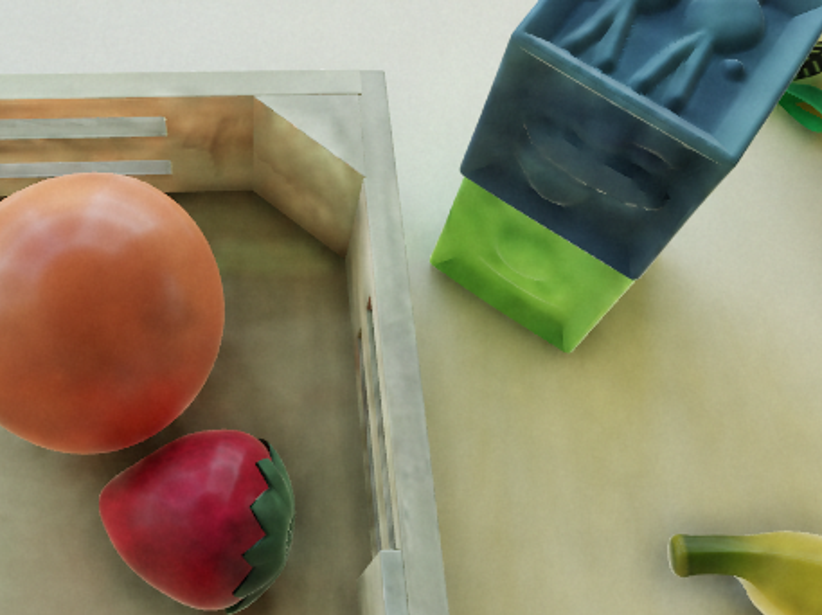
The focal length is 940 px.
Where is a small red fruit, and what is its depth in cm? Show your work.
Position in the image: (240, 533)
Edge pixels: (133, 571), (287, 474)
Apparent span = √((287 - 133)² + (571 - 474)²) = 182 px
Actual span ≈ 4.5 cm
Distance from the camera = focal length · actual span / apparent span = 940 · 4.5 / 182 = 23.2 cm
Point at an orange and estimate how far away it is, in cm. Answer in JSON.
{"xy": [33, 301], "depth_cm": 20.8}
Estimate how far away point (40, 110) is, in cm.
25.7
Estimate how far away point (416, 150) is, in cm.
32.1
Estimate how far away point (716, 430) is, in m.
0.288
